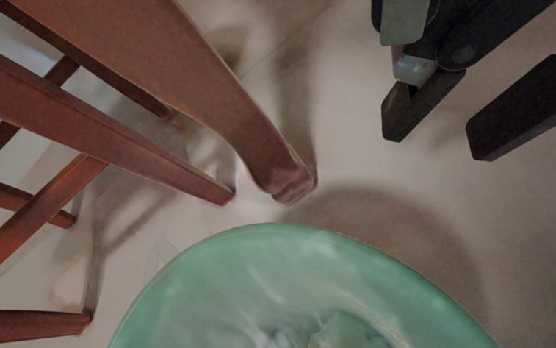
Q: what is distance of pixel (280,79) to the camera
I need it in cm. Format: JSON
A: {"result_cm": 55.3}
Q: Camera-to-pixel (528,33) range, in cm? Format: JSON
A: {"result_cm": 36.4}
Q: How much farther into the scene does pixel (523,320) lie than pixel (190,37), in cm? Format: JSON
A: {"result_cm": 7.5}
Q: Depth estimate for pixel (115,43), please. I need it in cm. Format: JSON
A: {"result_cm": 16.0}
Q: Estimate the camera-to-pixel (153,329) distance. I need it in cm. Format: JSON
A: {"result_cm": 18.5}
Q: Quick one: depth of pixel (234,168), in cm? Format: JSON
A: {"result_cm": 50.7}
